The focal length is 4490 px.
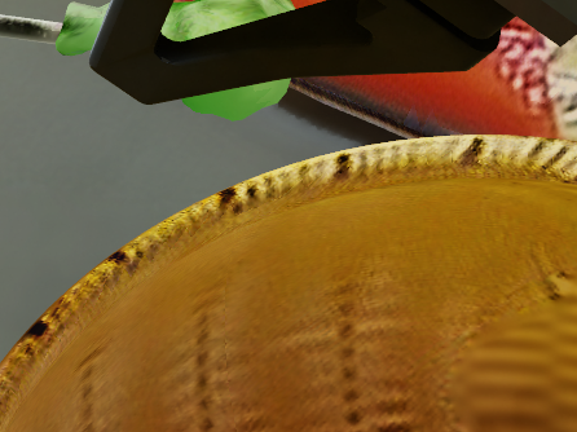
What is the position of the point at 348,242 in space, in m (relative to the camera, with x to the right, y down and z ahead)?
(0.012, 0.005, 0.917)

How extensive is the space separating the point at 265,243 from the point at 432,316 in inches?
2.08

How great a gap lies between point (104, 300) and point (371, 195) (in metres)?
0.067

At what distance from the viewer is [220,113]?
827 mm

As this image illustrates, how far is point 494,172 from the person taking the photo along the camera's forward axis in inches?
34.58

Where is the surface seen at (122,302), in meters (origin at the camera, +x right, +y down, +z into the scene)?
(-0.033, 0.017, 0.889)

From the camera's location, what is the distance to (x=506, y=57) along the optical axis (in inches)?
40.90

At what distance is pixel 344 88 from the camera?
1.054 metres

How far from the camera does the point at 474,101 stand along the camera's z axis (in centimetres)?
104.2

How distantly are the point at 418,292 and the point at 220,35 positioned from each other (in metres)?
0.138

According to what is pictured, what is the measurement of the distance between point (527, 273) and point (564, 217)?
25 millimetres

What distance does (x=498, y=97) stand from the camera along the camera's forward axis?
3.408 feet

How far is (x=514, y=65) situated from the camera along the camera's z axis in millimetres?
1038

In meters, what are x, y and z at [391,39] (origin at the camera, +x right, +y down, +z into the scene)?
(0.018, -0.031, 0.782)

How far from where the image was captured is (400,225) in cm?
91.5

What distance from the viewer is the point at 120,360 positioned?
0.915 m
